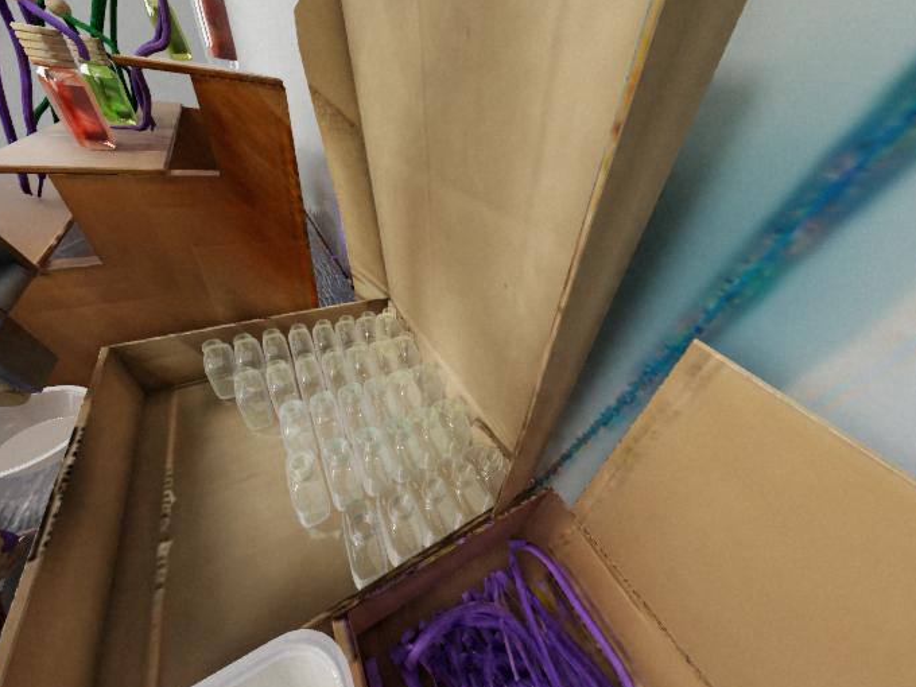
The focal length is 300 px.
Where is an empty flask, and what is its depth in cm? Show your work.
Location: (315, 497)
Edge pixels: (297, 450), (316, 524)
Span in pixels = √((316 − 297)² + (524 − 450)²) = 76 px
Physical span ≈ 4.2 cm
Depth = focal length × physical span / span in pixels = 300 × 4.2 / 76 = 16.6 cm
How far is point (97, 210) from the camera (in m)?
0.175
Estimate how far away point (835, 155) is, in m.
0.060
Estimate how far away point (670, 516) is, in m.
0.093
